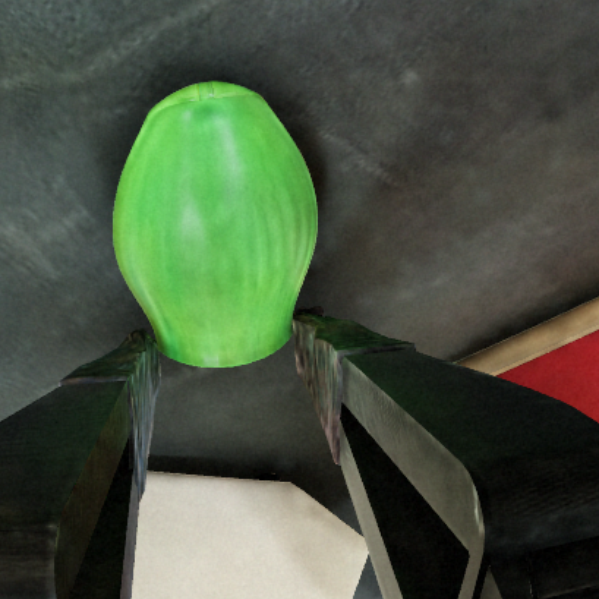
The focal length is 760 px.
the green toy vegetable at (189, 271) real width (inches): 1.3
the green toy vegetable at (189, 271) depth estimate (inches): 4.8
